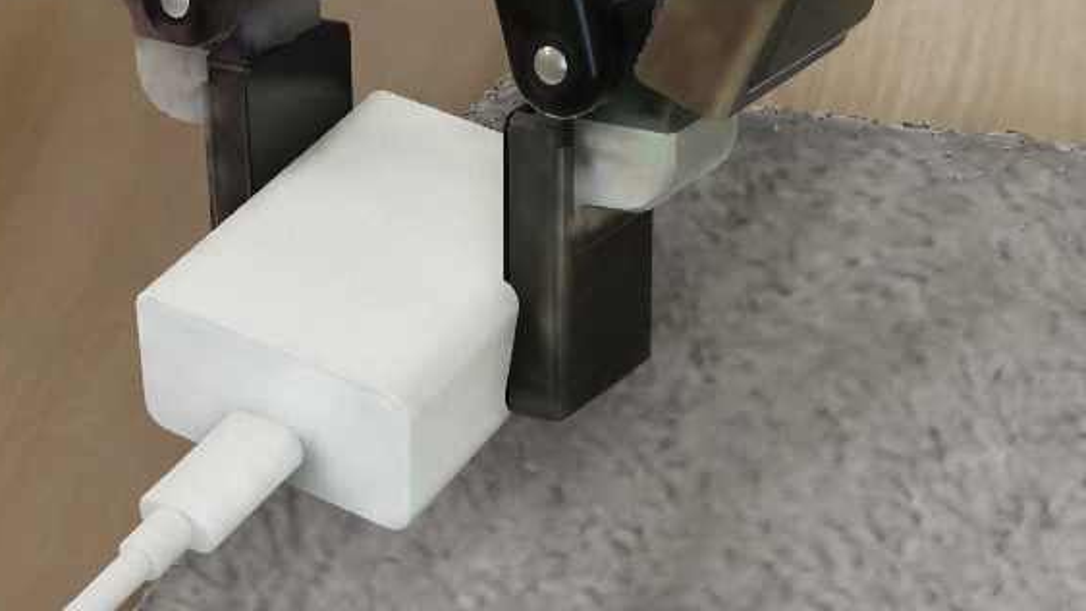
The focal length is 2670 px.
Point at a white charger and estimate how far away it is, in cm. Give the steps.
Position in the image: (369, 313)
Endpoints: (139, 330), (509, 417)
Apparent size = sqrt((509 - 139)**2 + (417 - 330)**2) = 380 px
Real size ~ 4.3 cm
Distance from the camera = focal length * real size / apparent size = 2670 * 4.3 / 380 = 30.2 cm
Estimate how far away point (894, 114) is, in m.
0.395
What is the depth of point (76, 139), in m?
0.439
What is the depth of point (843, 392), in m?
0.323
